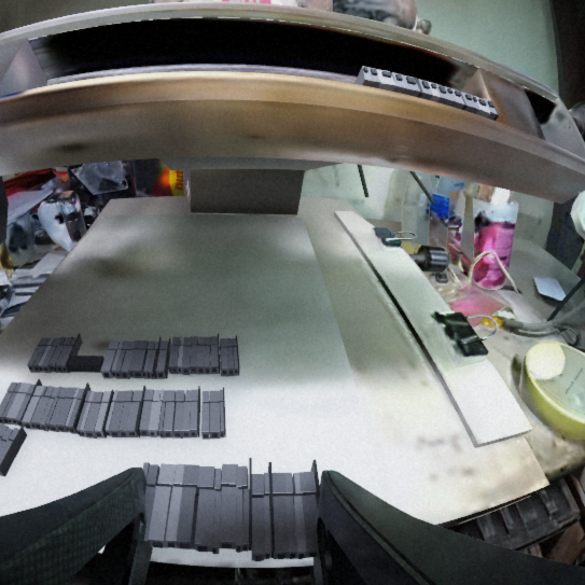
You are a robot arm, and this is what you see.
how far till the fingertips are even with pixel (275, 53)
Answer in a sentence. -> In the gripper's forward direction, the gap from the tips to pixel (275, 53) measures 3.4 cm.
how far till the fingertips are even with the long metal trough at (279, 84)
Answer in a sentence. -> In the gripper's forward direction, the gap from the tips to the long metal trough at (279, 84) measures 0.7 cm.
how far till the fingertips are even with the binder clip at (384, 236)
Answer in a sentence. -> In the gripper's forward direction, the gap from the tips to the binder clip at (384, 236) measures 24.0 cm.
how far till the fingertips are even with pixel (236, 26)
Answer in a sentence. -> In the gripper's forward direction, the gap from the tips to pixel (236, 26) measures 2.4 cm.
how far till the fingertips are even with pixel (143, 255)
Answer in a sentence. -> In the gripper's forward direction, the gap from the tips to pixel (143, 255) measures 21.1 cm.
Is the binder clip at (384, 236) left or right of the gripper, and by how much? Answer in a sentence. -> The lateral offset of the binder clip at (384, 236) from the gripper fingertips is 12.8 cm to the right.
